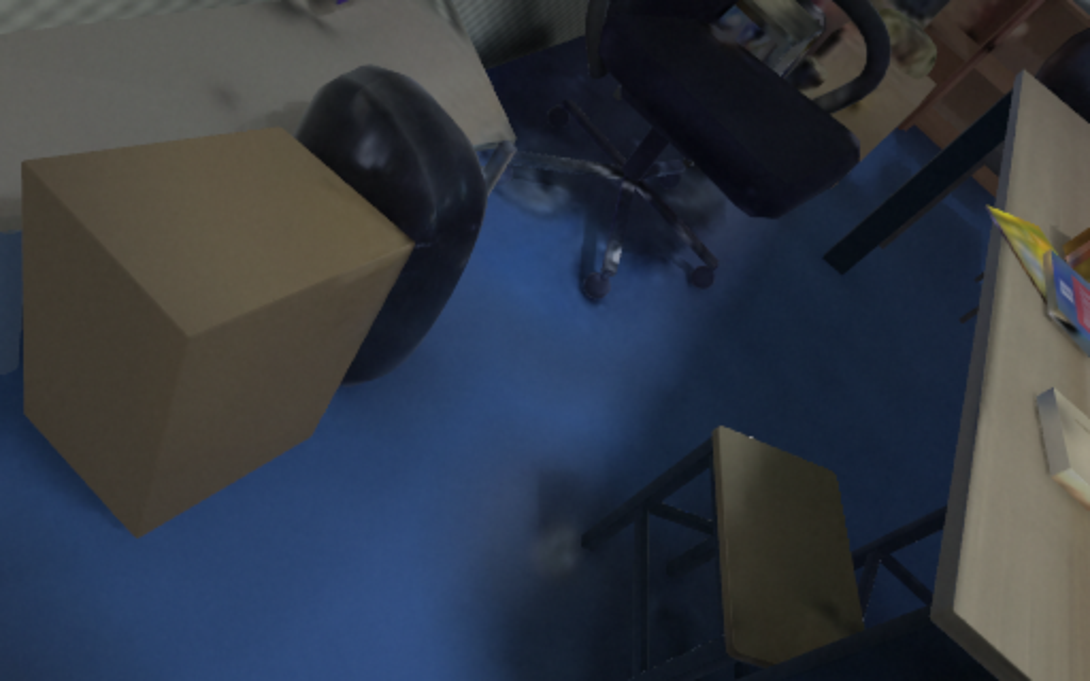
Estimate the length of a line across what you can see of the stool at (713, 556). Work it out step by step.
True size ≈ 32.4 cm
Endpoints: (632, 584), (842, 514)
Size in the image = sqrt((842 - 632)^2 + (584 - 514)^2) = 221 px
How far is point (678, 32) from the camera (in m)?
1.737
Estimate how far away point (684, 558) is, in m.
1.393
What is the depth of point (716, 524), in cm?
103.8
